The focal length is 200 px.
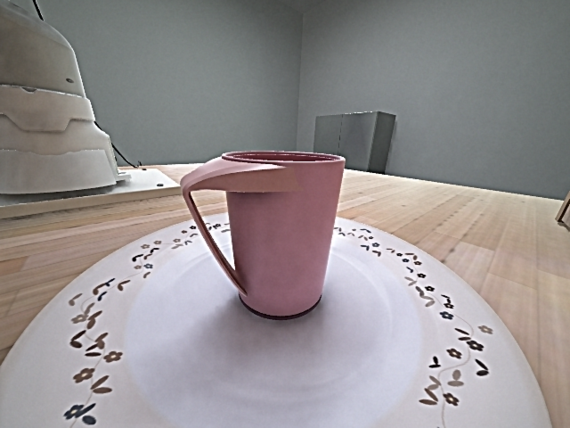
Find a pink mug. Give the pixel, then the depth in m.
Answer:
(264, 201), 0.101 m

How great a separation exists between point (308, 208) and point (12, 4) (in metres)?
0.484

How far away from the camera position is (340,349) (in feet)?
0.377

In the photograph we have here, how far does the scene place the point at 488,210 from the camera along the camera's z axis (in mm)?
399

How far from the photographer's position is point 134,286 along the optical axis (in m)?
0.142

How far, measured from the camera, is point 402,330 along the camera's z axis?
0.406ft

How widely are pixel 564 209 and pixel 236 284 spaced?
1.740ft

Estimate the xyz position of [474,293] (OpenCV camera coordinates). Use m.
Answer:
(0.125, 0.053, 0.135)

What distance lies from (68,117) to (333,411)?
0.479m

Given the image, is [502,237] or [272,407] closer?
[272,407]

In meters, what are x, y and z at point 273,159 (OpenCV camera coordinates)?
(-0.009, -0.043, 0.160)

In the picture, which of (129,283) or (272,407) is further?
(129,283)

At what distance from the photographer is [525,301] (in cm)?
16.4

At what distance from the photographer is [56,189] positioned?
1.005 feet

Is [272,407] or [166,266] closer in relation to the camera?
[272,407]

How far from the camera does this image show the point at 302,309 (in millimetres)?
132

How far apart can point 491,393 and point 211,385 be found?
0.119 m

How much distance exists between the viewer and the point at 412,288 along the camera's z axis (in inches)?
5.94
